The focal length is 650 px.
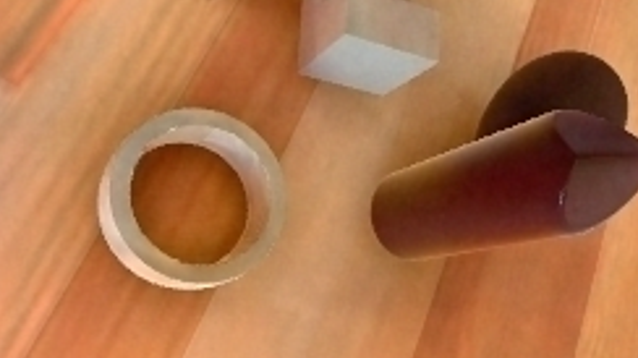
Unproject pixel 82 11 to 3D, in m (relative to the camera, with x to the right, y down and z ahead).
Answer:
(-0.056, -0.040, 0.162)

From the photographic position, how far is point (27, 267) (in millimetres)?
146

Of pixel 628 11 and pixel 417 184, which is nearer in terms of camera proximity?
pixel 417 184

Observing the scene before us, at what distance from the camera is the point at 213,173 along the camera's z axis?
6.61 inches

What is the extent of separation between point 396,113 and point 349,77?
0.02 meters

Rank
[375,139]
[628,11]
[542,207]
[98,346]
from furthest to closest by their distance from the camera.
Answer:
[628,11], [375,139], [98,346], [542,207]

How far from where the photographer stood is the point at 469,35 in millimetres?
217

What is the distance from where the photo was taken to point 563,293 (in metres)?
0.21

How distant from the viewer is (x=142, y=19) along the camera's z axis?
168 millimetres

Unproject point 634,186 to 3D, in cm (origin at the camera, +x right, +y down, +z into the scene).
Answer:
(6.6, 0.2, 13.1)

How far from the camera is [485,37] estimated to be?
22.0 cm

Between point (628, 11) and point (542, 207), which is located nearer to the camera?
point (542, 207)

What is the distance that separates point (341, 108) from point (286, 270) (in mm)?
50

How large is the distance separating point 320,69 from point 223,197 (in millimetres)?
44

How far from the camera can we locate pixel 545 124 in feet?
0.42

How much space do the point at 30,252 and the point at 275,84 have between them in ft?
0.24

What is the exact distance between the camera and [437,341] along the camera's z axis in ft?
0.61

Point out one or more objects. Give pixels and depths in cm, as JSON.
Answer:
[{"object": "small wooden block", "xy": [359, 16], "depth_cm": 16.1}, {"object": "pale ring", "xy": [268, 215], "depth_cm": 15.5}, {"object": "dark red pointed cylinder", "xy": [466, 194], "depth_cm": 14.6}]
